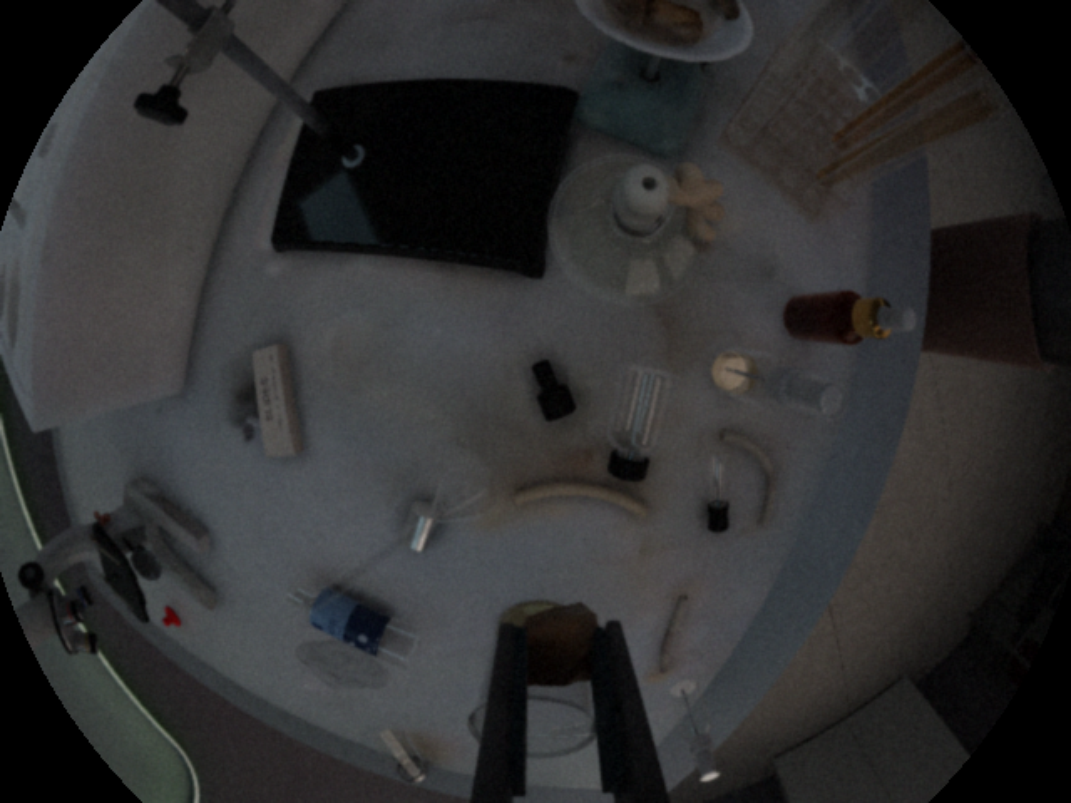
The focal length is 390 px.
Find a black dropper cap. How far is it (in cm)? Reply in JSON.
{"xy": [556, 404], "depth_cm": 20.9}
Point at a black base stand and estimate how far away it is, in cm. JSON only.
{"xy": [449, 141], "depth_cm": 19.0}
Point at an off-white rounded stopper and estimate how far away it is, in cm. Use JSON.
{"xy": [641, 189], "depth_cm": 11.3}
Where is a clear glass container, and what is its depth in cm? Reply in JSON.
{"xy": [673, 248], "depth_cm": 15.5}
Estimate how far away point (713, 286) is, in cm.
21.0
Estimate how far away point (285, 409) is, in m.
0.227
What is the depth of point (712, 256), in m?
0.207
